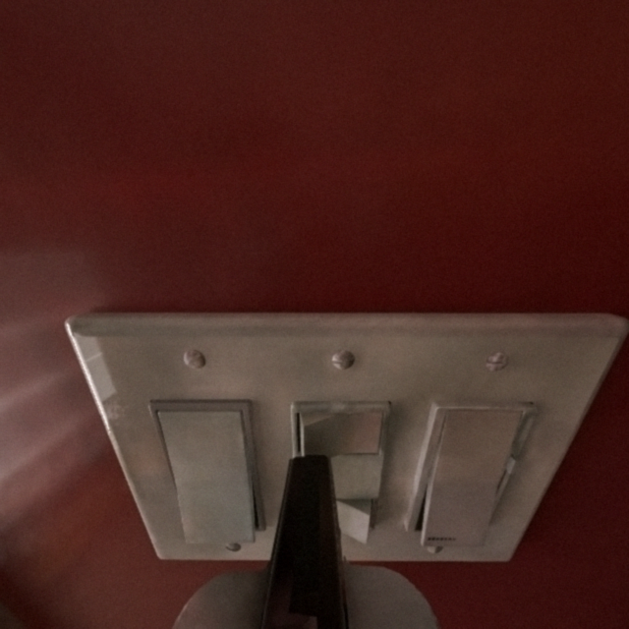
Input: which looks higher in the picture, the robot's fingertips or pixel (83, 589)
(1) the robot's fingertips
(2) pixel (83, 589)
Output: (1) the robot's fingertips
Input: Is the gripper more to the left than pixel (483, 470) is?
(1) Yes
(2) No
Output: (1) Yes
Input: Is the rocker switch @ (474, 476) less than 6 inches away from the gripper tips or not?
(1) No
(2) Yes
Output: (2) Yes
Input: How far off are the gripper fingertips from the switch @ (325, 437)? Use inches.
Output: 0.5 inches.
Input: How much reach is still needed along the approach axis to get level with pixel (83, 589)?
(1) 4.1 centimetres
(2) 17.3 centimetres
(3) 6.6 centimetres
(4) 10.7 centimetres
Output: (3) 6.6 centimetres
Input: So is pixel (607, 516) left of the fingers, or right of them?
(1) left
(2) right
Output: (2) right
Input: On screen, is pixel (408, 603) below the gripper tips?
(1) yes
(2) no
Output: (1) yes
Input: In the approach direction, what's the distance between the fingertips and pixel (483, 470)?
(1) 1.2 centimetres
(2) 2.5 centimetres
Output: (1) 1.2 centimetres
